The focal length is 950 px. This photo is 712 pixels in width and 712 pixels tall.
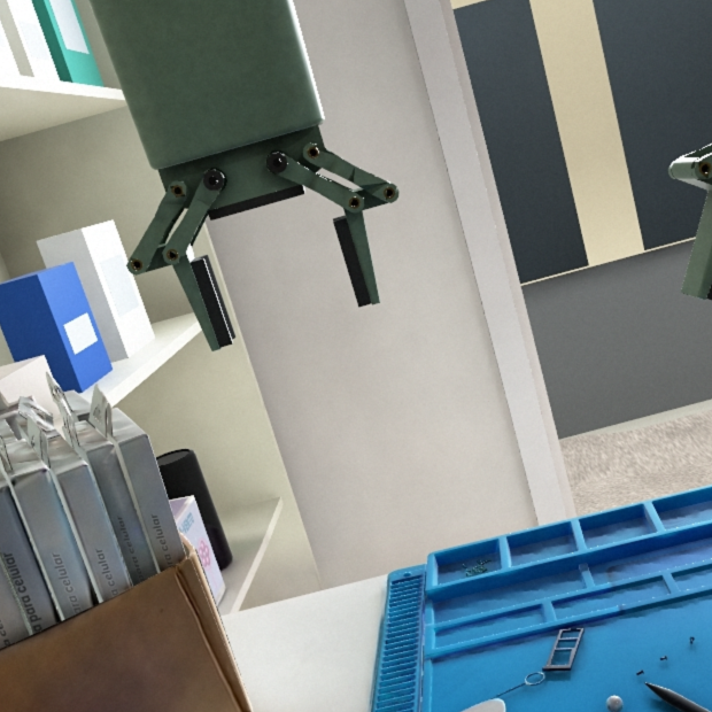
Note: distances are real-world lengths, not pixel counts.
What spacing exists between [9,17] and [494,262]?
76.8 centimetres

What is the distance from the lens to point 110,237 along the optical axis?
1318 millimetres

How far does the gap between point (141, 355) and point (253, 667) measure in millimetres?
709

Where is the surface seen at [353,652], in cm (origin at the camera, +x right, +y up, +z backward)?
(-0.2, -18.2, -58.0)

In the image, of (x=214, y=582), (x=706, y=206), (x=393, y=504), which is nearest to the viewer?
(x=706, y=206)

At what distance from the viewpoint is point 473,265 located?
5.102ft

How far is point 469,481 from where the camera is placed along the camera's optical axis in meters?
1.67

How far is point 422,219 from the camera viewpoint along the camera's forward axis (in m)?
1.57

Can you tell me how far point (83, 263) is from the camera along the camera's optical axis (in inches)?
48.65

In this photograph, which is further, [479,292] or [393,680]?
[479,292]

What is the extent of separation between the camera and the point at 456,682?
1.667 ft

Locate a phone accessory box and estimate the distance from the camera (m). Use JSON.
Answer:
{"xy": [0, 516], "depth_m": 0.463}

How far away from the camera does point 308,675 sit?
570 millimetres

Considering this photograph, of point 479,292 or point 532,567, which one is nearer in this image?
point 532,567

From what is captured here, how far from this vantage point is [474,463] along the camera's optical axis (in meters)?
1.66

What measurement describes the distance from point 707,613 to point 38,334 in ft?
2.66

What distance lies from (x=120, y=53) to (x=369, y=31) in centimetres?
108.3

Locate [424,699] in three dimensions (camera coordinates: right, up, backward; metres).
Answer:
(0.036, -0.183, -0.499)
